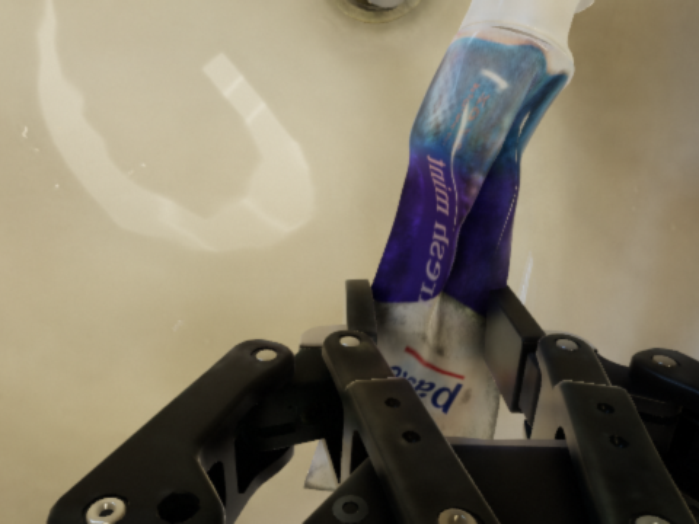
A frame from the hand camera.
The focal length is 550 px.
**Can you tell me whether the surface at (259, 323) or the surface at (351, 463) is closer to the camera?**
The surface at (351, 463) is the nearer one.

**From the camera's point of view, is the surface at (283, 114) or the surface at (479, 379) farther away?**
The surface at (283, 114) is farther.

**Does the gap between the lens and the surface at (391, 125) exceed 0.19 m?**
yes

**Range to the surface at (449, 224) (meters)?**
The surface at (449, 224) sits about 0.150 m away.

